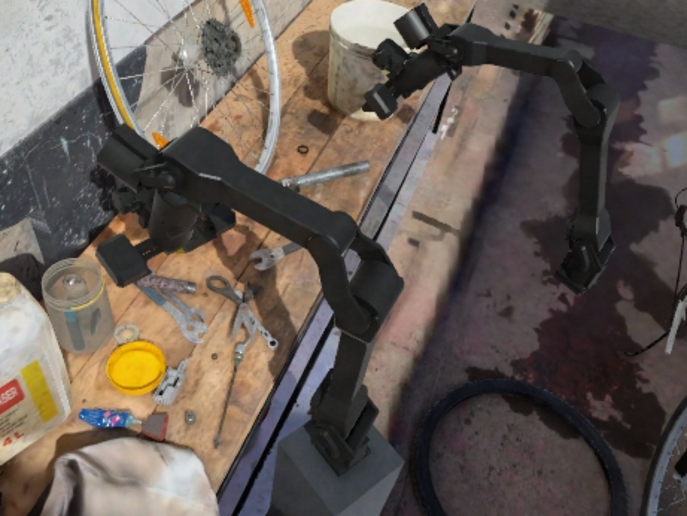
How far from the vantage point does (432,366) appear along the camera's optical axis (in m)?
2.264

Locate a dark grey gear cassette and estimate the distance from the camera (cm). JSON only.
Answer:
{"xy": [219, 48], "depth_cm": 116.2}

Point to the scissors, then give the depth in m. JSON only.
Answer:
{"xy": [234, 297], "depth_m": 1.143}

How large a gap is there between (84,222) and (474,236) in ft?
5.850

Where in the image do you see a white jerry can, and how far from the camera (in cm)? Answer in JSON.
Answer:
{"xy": [12, 387], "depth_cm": 82.5}

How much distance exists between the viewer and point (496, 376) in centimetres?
226.7

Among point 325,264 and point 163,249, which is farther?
point 163,249

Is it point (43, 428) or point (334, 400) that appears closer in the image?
point (334, 400)

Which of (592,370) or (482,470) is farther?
(592,370)

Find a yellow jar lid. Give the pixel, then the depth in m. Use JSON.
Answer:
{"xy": [149, 364], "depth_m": 1.054}

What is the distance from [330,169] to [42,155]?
57.0cm

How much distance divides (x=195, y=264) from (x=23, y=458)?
0.430 meters

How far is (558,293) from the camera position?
8.375 feet

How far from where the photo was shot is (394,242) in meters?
2.630

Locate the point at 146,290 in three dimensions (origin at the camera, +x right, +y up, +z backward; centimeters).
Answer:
(-35.0, -5.7, -114.5)

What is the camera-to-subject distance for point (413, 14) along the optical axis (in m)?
1.144

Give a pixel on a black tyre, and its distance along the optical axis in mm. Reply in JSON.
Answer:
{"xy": [613, 477], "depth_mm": 2027}

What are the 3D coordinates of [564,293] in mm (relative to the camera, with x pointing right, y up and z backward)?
(861, -136, -2556)

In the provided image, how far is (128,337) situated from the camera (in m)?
1.084

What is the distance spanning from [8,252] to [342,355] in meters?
0.702

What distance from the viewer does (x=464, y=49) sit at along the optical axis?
3.643ft

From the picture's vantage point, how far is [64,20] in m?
1.013

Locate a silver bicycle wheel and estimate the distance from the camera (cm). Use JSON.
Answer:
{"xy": [108, 73], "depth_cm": 96.8}
